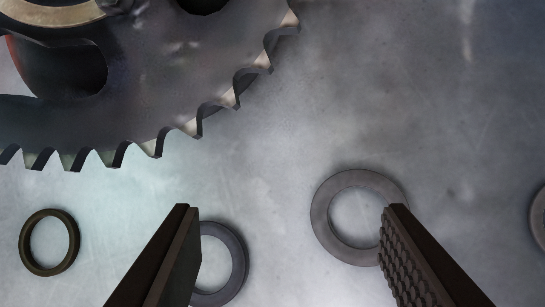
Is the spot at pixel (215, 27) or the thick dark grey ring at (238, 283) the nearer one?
spot at pixel (215, 27)
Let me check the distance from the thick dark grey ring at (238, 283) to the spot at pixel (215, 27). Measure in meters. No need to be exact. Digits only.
0.11
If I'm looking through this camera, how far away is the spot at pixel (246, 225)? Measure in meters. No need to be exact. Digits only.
0.18
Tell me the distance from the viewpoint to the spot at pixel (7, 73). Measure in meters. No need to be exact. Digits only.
0.22
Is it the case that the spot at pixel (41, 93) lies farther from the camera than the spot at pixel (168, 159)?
No.
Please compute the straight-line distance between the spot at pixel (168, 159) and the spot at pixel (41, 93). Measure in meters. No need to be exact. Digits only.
0.06
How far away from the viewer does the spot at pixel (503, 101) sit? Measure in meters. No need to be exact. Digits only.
0.16
